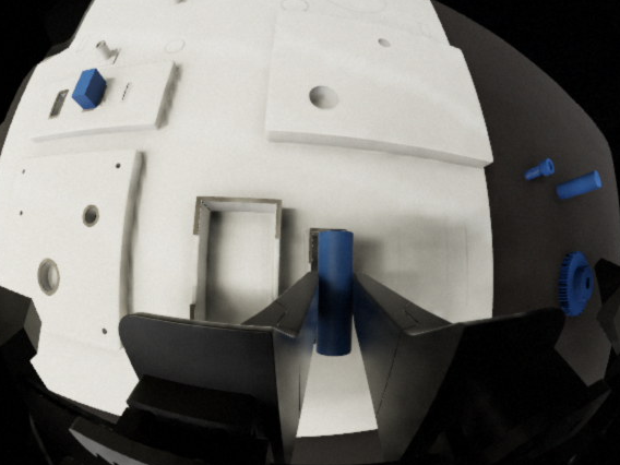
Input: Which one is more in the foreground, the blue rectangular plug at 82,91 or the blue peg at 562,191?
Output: The blue rectangular plug
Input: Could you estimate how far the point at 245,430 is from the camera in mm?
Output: ~34 mm
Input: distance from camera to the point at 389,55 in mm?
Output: ~151 mm
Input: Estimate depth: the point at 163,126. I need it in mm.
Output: ~136 mm
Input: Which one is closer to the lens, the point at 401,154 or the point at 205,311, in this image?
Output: The point at 205,311
